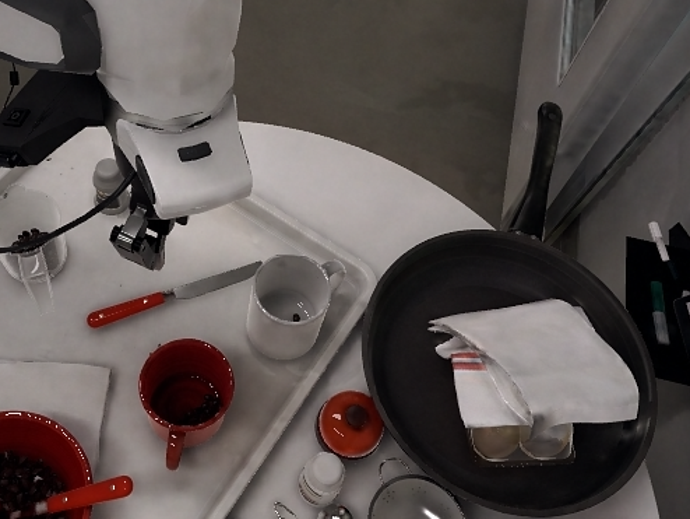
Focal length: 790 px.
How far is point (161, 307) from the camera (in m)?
0.88
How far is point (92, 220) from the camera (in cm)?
93.7
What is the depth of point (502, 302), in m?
0.92
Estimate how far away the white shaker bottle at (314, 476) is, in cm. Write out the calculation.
Real span ≈ 4.1 cm
Opposite edges: (301, 469), (340, 489)
Span in the image = √((340 - 301)² + (489 - 469)²) = 44 px
Distance = focal length × real span / span in the image = 790 × 4.1 / 44 = 73.6 cm
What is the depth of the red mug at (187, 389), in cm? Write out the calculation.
Real span ≈ 10.8 cm
Opposite edges: (169, 341), (207, 440)
Span in the image = √((207 - 169)² + (440 - 341)²) = 106 px
Distance = focal length × real span / span in the image = 790 × 10.8 / 106 = 80.5 cm
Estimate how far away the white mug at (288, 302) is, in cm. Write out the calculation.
Real span ≈ 8.1 cm
Opposite edges: (251, 285), (323, 318)
Span in the image = √((323 - 251)² + (318 - 285)²) = 79 px
Distance = focal length × real span / span in the image = 790 × 8.1 / 79 = 81.0 cm
